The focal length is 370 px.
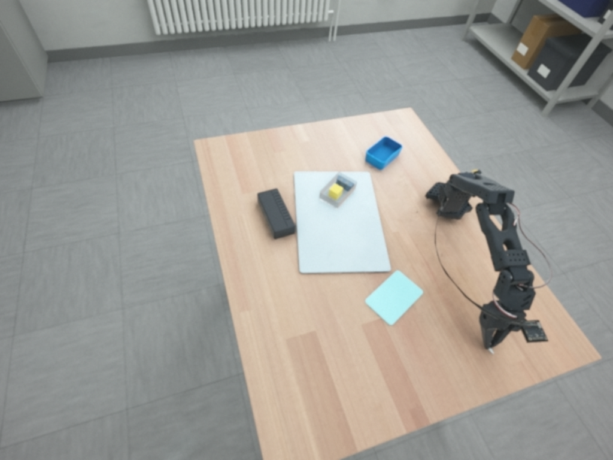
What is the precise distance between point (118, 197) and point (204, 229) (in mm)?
478

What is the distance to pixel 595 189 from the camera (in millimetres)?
2077

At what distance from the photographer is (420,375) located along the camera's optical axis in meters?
0.67

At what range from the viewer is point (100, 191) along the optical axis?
182.1 centimetres

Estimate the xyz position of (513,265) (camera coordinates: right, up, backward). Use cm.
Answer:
(35.0, -6.0, -62.2)

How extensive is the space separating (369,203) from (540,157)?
1855mm

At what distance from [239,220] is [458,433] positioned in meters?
1.11

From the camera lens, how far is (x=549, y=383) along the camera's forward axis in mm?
1422

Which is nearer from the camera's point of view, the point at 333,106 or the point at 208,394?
the point at 208,394

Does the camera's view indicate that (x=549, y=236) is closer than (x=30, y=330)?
No

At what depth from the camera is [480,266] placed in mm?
816

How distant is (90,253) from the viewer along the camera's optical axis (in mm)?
1614

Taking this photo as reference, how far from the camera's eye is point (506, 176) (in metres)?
2.09

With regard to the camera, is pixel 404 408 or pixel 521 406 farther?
pixel 521 406

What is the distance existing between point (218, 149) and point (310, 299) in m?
0.49

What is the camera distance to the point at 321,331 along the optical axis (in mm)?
703

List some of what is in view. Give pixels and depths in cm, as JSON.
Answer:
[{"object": "black box", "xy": [276, 221], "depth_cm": 81.1}, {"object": "blue rectangular bin", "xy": [391, 148], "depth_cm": 101.7}, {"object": "pale blue-grey board", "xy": [354, 249], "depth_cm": 81.3}, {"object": "clear plastic container", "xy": [323, 191], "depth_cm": 89.3}, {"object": "light cyan rectangle", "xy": [384, 299], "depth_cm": 75.0}]

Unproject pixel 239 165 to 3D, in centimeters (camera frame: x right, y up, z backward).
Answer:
(-17.3, 16.6, -94.6)
